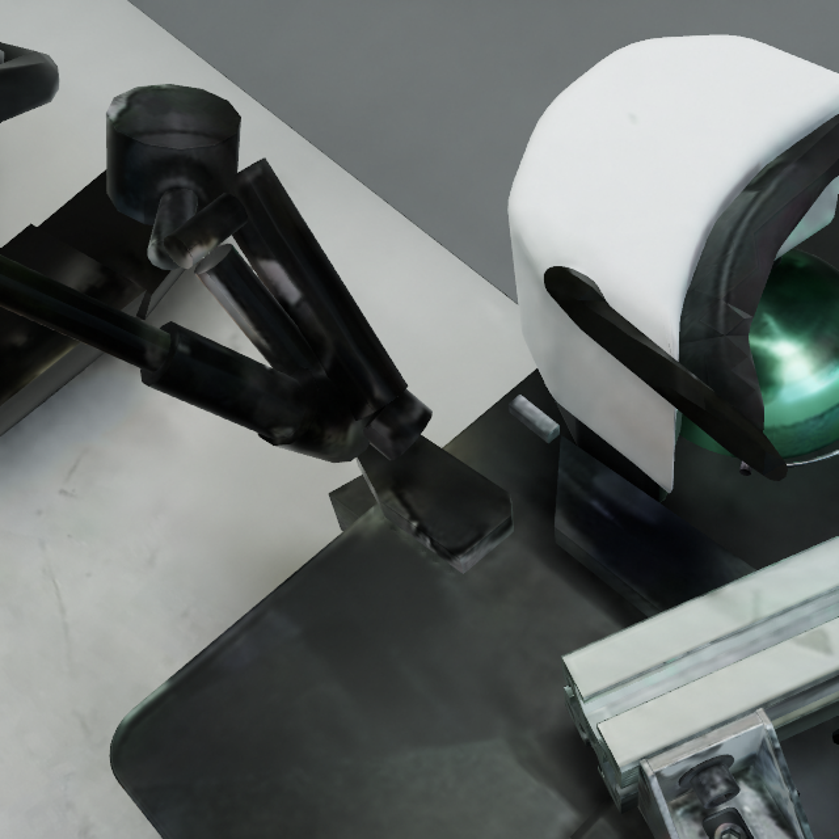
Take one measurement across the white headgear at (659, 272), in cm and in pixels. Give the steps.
Actual span ≈ 15.0 cm
Edge pixels: (625, 457), (703, 35)
Span in the image = √((703 − 625)² + (457 − 35)²) = 429 px
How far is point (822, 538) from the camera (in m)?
0.45
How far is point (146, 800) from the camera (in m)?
0.43
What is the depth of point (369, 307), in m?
1.47
